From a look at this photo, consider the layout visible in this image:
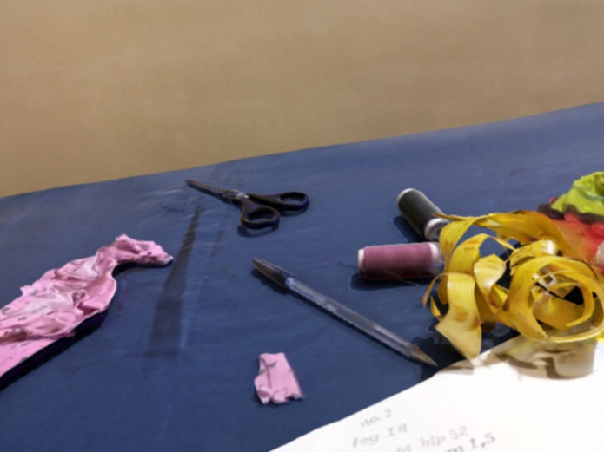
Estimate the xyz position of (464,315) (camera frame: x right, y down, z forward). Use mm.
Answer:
(85, 47, 294)

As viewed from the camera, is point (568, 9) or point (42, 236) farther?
point (568, 9)

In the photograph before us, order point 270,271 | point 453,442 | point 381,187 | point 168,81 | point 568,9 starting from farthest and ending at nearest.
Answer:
point 168,81 → point 568,9 → point 381,187 → point 270,271 → point 453,442

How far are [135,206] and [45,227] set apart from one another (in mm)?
90

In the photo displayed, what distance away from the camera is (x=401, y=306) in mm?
357

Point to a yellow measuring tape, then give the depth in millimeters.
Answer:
(463,320), 294 millimeters

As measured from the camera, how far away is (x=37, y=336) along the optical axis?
1.309 ft

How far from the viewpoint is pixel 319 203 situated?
48.9cm

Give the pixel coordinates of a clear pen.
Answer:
[296, 285]

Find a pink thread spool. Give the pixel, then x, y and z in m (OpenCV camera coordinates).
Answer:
[431, 265], at (0.084, 0.026, 0.366)

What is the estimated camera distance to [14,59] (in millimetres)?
1069

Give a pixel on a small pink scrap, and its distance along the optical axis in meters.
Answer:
(270, 386), 0.321 meters

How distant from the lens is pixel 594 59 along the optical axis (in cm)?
70.4

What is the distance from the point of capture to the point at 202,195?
1.774 ft

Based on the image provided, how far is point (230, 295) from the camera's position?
0.403 metres

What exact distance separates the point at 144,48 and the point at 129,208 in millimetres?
491

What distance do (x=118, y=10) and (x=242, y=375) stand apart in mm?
784

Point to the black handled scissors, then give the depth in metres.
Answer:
(275, 203), 0.485 metres

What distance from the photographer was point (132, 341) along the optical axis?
38.4 cm

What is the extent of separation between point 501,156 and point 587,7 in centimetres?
32.5

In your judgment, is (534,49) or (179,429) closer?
(179,429)

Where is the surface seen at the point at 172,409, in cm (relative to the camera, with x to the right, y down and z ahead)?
(-7.4, 10.5, 32.5)
